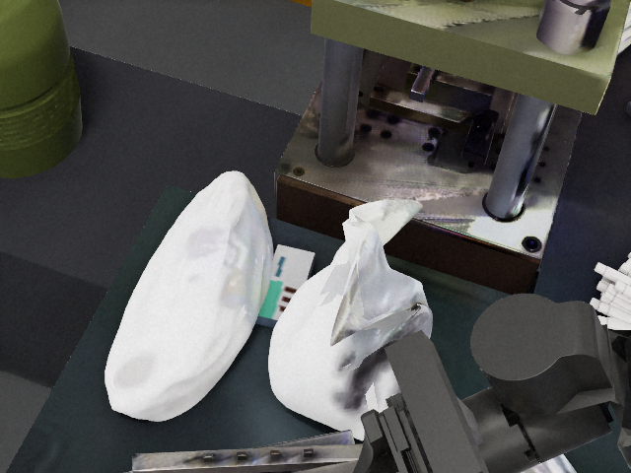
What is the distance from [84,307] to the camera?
148.6 centimetres

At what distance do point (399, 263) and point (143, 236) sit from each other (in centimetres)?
29.6

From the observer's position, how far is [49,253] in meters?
1.436

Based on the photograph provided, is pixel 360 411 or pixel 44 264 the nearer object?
pixel 360 411

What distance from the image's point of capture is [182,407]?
92.1 centimetres

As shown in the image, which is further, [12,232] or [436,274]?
[12,232]

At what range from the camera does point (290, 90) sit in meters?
2.438

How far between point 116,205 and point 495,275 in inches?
28.22

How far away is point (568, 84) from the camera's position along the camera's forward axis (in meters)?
0.807

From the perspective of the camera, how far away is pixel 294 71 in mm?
2480

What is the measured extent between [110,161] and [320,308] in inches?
32.09

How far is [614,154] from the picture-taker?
1.071 metres

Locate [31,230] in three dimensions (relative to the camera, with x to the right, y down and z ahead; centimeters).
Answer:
(-45.5, -1.0, 146.2)

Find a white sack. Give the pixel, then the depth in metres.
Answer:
(196, 325), 0.903 metres

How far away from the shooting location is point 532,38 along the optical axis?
2.656ft

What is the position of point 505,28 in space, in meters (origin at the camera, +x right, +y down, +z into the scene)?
(0.170, -0.187, 0.817)

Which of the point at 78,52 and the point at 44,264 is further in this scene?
the point at 78,52

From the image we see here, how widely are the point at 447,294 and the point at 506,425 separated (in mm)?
458
